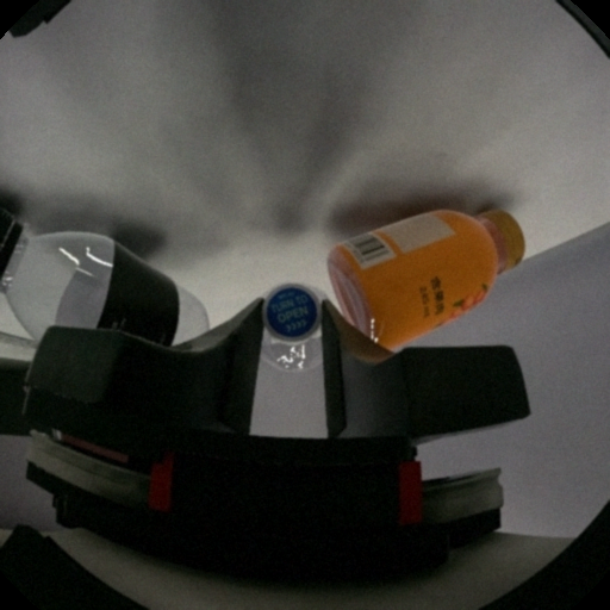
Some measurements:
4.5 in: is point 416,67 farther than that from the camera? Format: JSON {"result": false}
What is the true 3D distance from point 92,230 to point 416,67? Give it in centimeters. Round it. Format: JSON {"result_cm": 14}
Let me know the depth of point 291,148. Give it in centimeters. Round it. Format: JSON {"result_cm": 9}
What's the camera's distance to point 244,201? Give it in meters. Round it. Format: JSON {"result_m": 0.11}
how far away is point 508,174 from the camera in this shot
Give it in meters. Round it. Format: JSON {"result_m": 0.11}
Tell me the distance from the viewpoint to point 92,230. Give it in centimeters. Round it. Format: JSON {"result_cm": 10}
